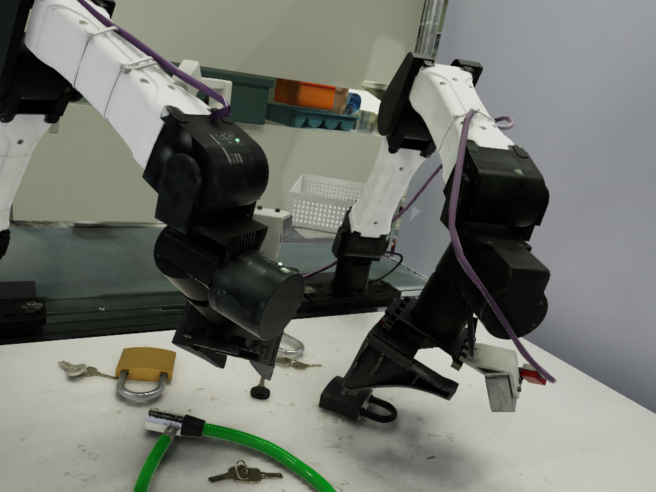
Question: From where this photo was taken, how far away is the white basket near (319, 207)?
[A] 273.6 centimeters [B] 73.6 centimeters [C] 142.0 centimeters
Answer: C

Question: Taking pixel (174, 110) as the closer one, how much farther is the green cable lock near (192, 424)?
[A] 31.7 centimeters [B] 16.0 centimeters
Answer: B

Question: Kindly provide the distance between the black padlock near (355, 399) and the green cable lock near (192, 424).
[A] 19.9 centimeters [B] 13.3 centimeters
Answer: A

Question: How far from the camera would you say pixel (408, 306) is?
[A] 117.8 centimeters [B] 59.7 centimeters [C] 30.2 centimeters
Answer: B

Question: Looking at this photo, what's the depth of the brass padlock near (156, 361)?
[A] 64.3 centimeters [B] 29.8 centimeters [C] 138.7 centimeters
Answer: A

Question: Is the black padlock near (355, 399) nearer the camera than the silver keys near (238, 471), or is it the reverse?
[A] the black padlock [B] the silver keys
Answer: B

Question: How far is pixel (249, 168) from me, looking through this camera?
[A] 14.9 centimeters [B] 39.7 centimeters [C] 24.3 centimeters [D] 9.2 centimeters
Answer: B

